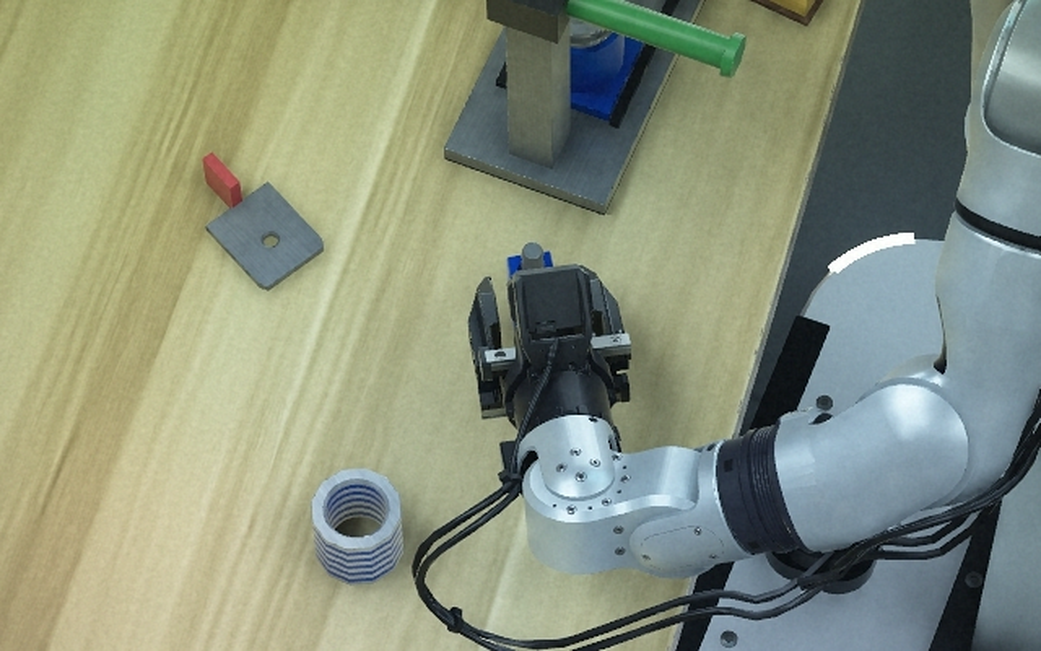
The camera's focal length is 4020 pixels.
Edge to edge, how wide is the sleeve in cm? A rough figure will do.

5 cm

